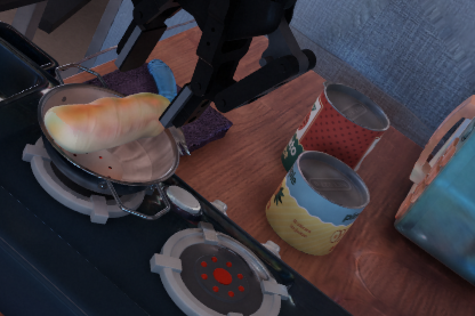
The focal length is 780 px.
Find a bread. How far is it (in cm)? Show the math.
Position in the image: (61, 123)
Edge pixels: (104, 98), (113, 147)
Size in pixels = sqrt((113 - 104)^2 + (147 - 98)^2) = 50 px
Physical size: about 3.1 cm
Depth = focal length * physical size / size in pixels = 780 * 3.1 / 50 = 48.4 cm
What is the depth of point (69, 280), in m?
0.43
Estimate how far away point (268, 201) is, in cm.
65.4
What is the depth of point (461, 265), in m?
0.67
